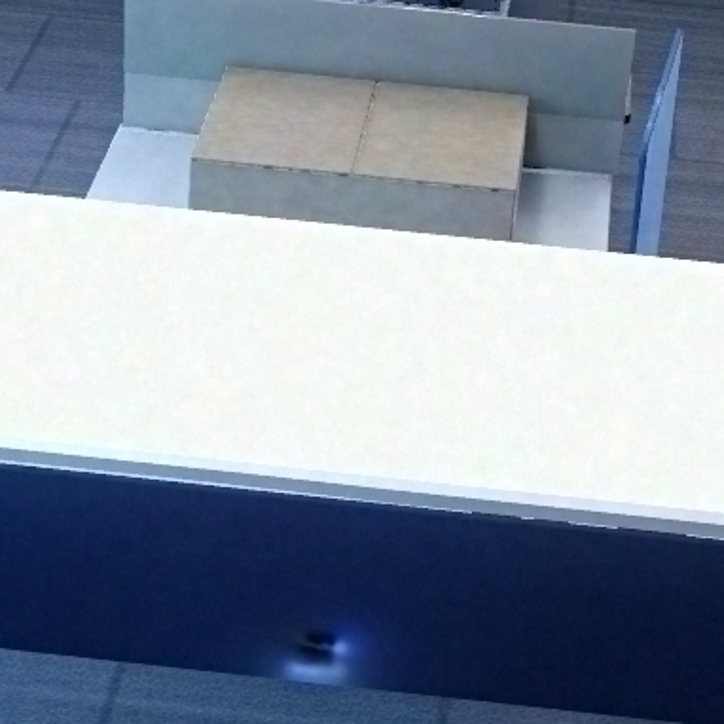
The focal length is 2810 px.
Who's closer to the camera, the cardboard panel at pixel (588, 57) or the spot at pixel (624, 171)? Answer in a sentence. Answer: Comparing the cardboard panel at pixel (588, 57) with the spot at pixel (624, 171), the nearer to the camera is the cardboard panel at pixel (588, 57).
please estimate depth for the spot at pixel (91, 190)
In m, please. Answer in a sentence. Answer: The photo places the spot at pixel (91, 190) at a depth of 4.48 m.
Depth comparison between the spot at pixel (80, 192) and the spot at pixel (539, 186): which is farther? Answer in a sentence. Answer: Comparing the spot at pixel (80, 192) with the spot at pixel (539, 186), the object at greater depth is the spot at pixel (80, 192).
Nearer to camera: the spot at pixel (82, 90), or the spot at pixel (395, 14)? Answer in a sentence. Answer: Comparing how far the spot at pixel (82, 90) and the spot at pixel (395, 14) are from the camera, the nearer is the spot at pixel (395, 14).
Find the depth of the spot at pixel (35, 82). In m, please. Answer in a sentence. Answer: The spot at pixel (35, 82) has a depth from the camera of 6.39 m.
